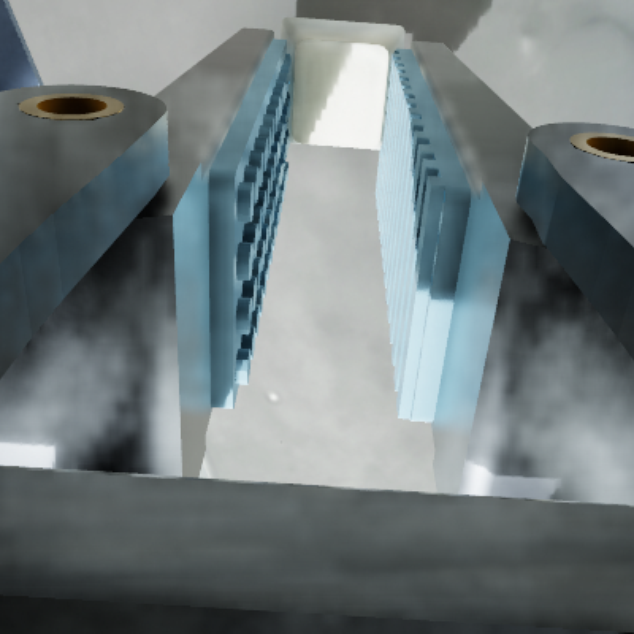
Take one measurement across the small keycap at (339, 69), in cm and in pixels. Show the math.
True span ≈ 1.8 cm
Endpoints: (334, 145), (343, 20)
Span in pixels = sqrt((343 - 334)^2 + (145 - 20)^2) = 125 px
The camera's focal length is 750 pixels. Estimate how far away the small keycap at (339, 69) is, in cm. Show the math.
Distance = focal length * true span / span in pixels = 750 * 1.8 / 125 = 10.8 cm
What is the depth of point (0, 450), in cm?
5.1
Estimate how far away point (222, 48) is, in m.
0.093
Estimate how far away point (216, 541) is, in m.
0.023
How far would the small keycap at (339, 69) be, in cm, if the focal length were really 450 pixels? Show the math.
Distance = focal length * true span / span in pixels = 450 * 1.8 / 125 = 6.5 cm
